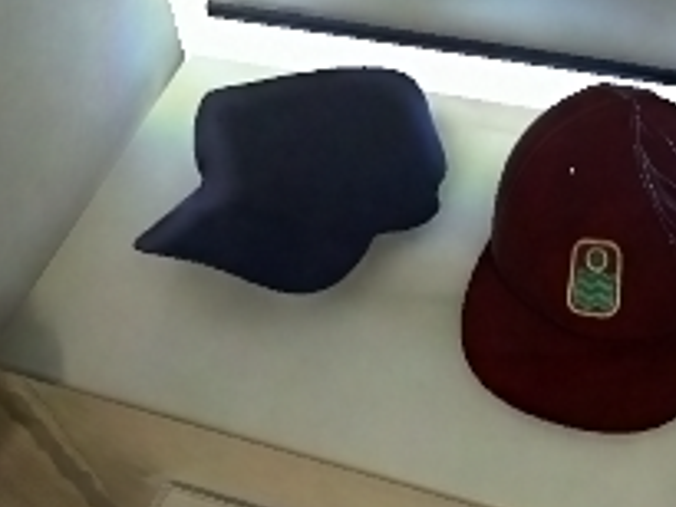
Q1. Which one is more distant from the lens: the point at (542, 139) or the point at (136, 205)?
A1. The point at (136, 205).

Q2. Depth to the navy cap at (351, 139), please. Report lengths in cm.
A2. 77.0 cm.

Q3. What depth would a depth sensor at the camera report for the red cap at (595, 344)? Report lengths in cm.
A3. 68.2 cm.

